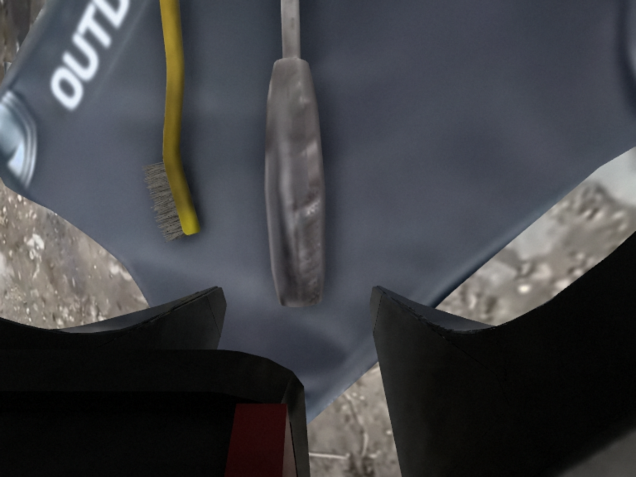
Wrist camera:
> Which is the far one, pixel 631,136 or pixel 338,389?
pixel 338,389
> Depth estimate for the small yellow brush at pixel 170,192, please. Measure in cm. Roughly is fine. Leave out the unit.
20
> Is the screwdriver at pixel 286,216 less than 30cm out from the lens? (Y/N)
Y
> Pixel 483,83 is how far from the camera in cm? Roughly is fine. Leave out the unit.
15
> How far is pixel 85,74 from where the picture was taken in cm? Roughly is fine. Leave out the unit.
23
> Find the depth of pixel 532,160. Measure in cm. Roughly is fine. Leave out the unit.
14
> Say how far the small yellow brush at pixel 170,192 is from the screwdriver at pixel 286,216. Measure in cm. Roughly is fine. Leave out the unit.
8
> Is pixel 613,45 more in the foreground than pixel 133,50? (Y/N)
Y
